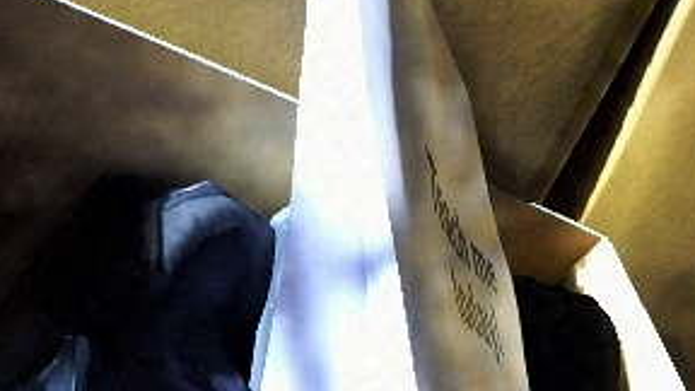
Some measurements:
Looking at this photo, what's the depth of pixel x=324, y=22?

261 mm

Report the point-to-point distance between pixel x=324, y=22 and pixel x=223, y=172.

194 mm

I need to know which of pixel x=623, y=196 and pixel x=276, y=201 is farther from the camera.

pixel x=623, y=196

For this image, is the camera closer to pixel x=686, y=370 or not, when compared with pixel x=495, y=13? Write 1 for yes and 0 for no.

0

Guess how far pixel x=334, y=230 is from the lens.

234 mm

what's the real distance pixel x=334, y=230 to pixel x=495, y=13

276 mm

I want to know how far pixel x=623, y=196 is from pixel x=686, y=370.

183 mm

